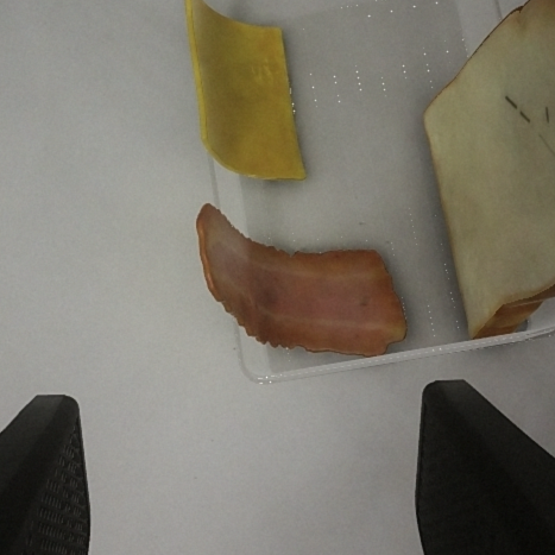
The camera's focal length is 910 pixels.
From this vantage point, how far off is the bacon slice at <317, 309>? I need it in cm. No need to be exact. about 42 cm
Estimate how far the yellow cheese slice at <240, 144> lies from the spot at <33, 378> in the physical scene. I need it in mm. about 148 mm
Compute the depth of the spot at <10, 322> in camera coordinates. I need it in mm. about 437 mm
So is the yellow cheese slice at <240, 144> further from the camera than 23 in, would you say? no
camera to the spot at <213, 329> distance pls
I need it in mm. about 426 mm
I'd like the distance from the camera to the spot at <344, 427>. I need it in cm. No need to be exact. about 41 cm
